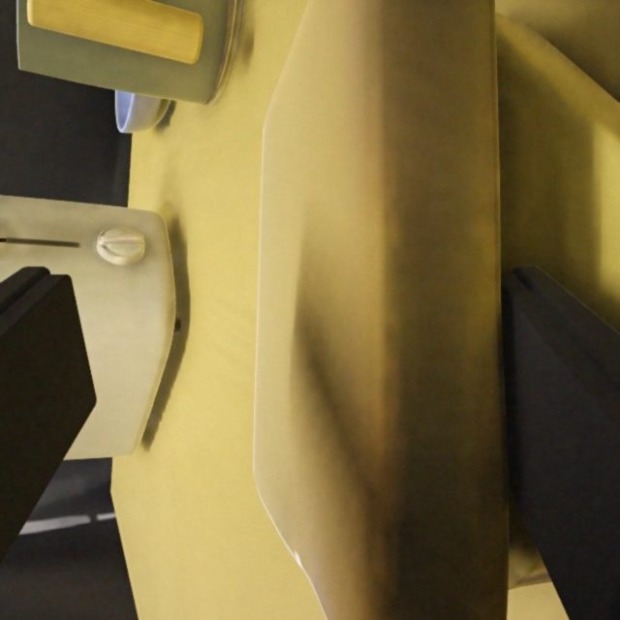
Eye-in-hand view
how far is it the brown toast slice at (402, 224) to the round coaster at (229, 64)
28.3 cm
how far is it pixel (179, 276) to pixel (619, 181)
36.9 cm
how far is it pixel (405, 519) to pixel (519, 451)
1.7 cm
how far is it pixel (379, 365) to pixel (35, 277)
4.8 cm
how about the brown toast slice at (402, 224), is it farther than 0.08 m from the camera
No
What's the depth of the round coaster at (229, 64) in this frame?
31.0 cm
